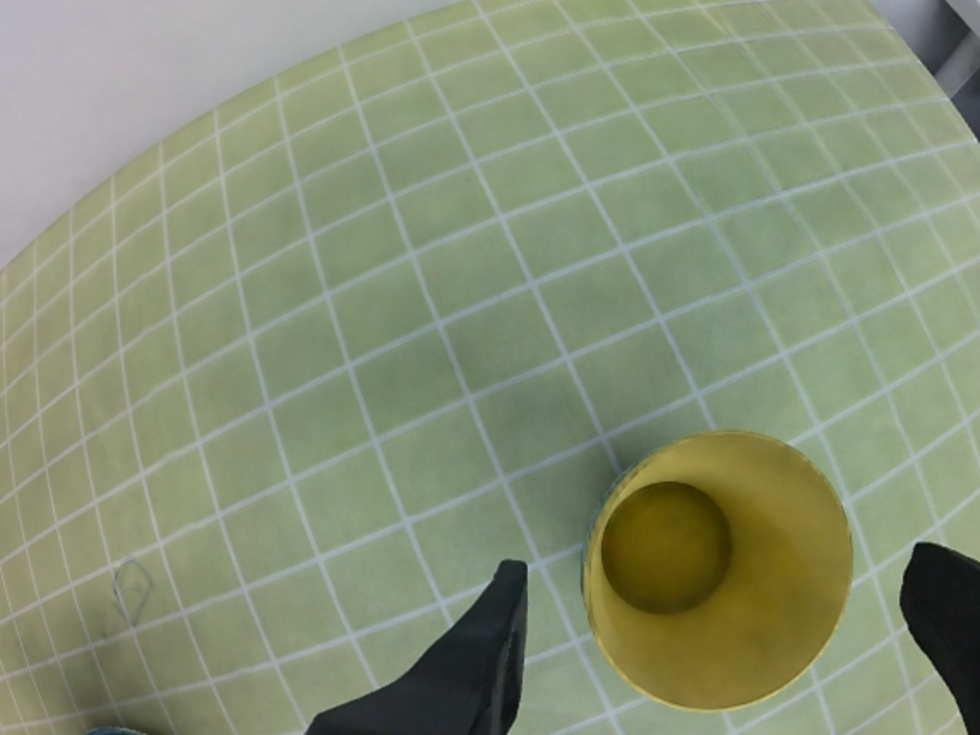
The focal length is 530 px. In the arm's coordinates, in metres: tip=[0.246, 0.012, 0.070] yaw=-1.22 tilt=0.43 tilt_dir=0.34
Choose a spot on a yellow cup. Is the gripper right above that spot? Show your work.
Yellow cup: pixel (735, 588)
Where the gripper would land: (669, 552)
Offset right in the image ~ 0.023 m
Offset up in the image ~ -0.013 m
Image right, in the arm's axes = (cos(yaw), sin(yaw)) = (cos(-1.22), sin(-1.22)) = (0.344, -0.939)
Image up, in the arm's axes = (-sin(yaw), cos(yaw)) = (0.939, 0.344)
Move = offset right * image right + offset up * image up = 0.023 * (0.344, -0.939) + (-0.013) * (0.939, 0.344) = (-0.004, -0.026) m
Target = tip + move = (0.246, 0.012) + (-0.004, -0.026) = (0.242, -0.014) m
Length of the move = sqrt((-0.004)**2 + (-0.026)**2) = 0.026 m
Lined up (within 0.02 m)? 0.026 >= 0.02, so no
